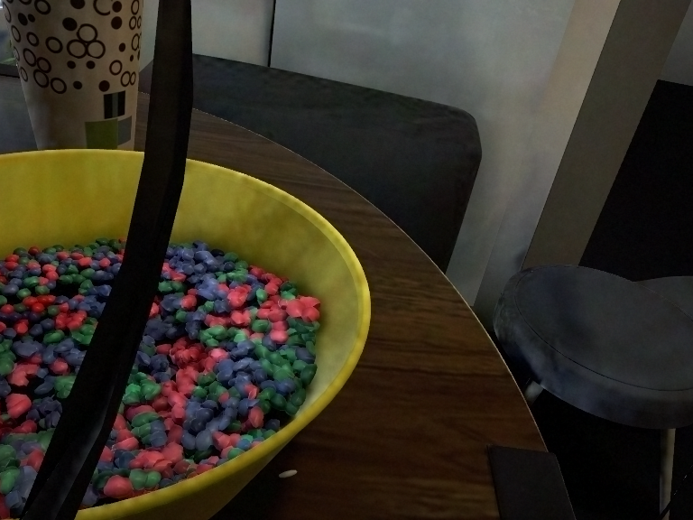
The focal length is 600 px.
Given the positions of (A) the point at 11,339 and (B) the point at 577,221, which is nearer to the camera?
(A) the point at 11,339

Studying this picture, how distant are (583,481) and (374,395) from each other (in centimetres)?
161.5

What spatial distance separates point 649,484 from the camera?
5.459 ft

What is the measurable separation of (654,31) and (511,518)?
1721 millimetres

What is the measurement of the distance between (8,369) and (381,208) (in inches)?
57.78

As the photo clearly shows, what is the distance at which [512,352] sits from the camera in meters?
1.37

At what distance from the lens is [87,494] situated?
0.15 meters

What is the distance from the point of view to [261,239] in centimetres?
24.6

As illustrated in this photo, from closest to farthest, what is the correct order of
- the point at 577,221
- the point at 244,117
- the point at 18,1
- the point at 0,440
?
the point at 0,440 → the point at 18,1 → the point at 244,117 → the point at 577,221

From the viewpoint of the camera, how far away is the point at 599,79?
167.3 cm

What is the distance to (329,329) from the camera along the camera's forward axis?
0.665ft

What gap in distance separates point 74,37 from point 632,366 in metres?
1.26

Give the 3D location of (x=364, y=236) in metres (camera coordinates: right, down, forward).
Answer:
(0.011, -0.014, 0.361)

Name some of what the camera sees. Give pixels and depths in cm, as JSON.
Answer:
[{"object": "gravel", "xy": [287, 307], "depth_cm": 20.9}, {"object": "chair", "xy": [634, 355], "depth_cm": 131.5}]

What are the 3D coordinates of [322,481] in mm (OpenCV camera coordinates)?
(-8, 77, 210)

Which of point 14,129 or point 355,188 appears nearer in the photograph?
point 14,129

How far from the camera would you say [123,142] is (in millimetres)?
390

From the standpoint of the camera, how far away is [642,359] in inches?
51.40
